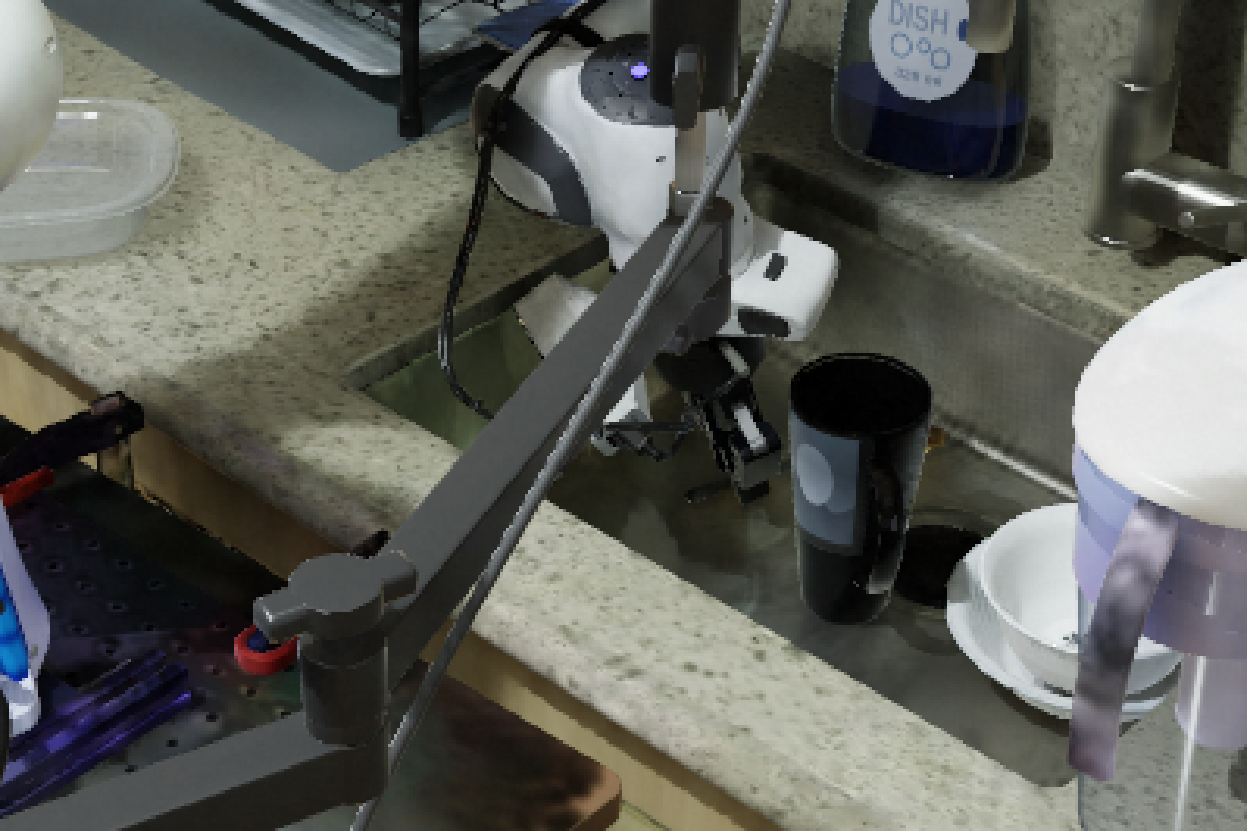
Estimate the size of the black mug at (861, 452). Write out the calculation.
Real span ≈ 17.0 cm
Endpoints: (861, 353), (861, 624)
Apparent span = 624 − 353 = 271 px
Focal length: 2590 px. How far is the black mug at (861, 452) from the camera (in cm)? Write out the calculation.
Depth = focal length × real span / apparent span = 2590 × 17.0 / 271 = 162.5 cm
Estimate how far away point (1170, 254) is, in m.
1.688
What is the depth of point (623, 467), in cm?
173.4
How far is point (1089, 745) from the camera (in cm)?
109.8
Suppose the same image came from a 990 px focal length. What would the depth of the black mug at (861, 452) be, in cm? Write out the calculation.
Depth = focal length × real span / apparent span = 990 × 17.0 / 271 = 62.1 cm
